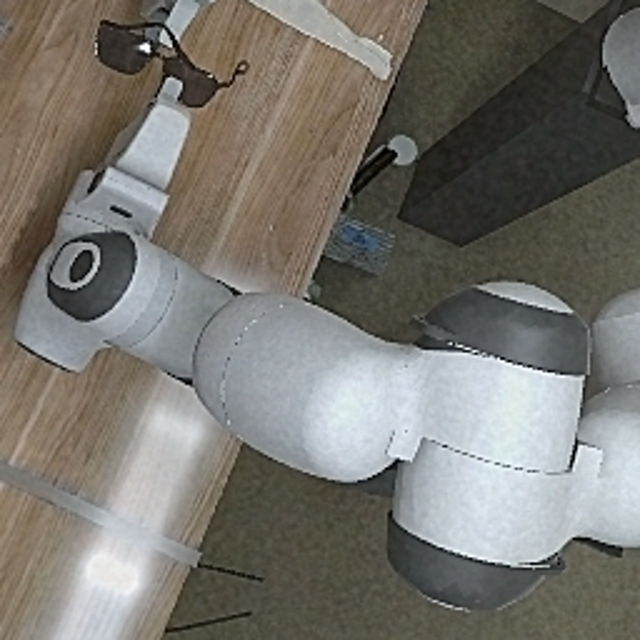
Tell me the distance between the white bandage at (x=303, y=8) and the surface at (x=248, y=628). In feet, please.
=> ~3.9 ft.
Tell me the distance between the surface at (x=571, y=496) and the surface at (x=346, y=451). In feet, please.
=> ~0.5 ft.
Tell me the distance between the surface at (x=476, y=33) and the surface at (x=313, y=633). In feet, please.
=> ~3.9 ft.
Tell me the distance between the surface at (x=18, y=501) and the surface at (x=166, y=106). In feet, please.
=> ~1.6 ft.
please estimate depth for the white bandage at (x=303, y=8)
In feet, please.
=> ~4.7 ft.
